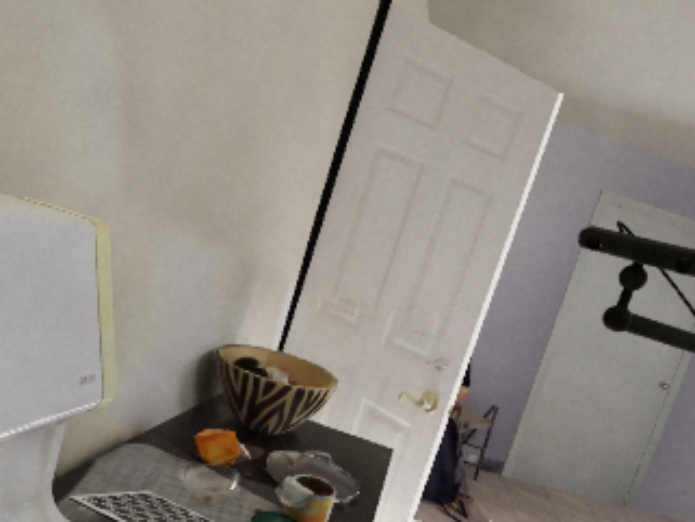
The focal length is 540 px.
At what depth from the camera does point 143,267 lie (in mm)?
943

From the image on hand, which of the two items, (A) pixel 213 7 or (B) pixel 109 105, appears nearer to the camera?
(B) pixel 109 105

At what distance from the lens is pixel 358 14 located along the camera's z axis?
172.2cm

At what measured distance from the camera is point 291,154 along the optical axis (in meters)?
1.50

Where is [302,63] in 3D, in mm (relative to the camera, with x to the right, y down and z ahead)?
(-115, -469, 1395)

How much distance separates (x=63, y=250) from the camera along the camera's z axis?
412 millimetres

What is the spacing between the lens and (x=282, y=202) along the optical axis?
5.021ft

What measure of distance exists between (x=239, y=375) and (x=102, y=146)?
0.59 meters

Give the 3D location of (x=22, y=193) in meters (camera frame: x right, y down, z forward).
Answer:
(-0.384, -0.074, 0.655)

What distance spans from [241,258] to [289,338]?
0.66 meters

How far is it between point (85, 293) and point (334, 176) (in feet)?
4.91

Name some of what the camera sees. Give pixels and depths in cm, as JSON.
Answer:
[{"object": "patterned bowl", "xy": [286, 412], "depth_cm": 120.3}]

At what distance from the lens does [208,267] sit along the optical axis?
1189mm

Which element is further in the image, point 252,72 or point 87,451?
point 252,72

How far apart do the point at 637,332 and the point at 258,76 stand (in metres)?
0.87

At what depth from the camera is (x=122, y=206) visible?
0.84m

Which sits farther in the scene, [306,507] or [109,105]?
[306,507]

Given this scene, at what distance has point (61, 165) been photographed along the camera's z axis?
705 mm
